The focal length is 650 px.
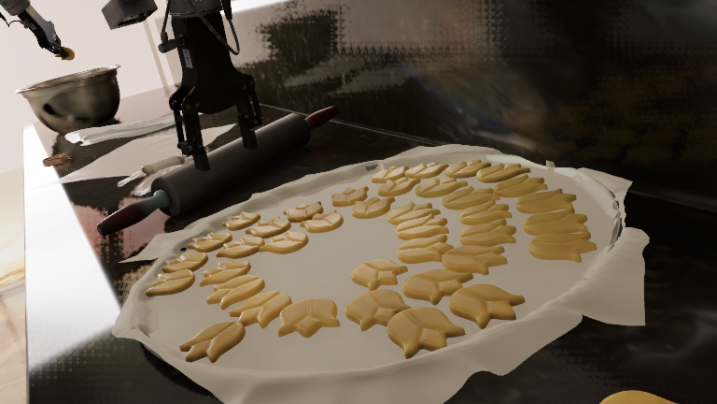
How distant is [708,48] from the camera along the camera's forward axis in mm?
439

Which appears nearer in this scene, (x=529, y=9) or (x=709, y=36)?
(x=709, y=36)

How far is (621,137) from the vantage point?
0.533 metres

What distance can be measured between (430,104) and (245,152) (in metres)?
0.243

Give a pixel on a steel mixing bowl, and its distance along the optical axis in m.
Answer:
(75, 97), 1.569 m

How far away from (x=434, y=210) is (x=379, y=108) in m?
0.353

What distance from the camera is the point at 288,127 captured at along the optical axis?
89.8 cm

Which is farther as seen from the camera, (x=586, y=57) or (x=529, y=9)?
(x=529, y=9)

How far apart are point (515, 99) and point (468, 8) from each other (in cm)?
10.5

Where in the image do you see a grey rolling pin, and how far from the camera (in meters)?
(193,181), 0.758 meters

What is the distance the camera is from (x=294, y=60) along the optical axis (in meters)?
1.127

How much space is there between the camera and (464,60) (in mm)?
688

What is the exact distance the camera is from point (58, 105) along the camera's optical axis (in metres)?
1.566

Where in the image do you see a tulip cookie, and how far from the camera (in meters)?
[235, 223], 0.661 meters

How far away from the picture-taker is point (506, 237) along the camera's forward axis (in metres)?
0.495

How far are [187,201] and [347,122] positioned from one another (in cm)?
34.4

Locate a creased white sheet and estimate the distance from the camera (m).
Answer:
(111,132), 1.374 m

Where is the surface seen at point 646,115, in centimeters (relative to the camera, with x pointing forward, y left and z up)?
(50.3, -22.3, 6.7)

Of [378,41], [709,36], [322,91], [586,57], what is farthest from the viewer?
[322,91]

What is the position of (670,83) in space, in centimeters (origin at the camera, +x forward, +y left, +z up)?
(47.4, -22.8, 8.6)

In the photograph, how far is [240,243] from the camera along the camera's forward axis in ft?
1.984
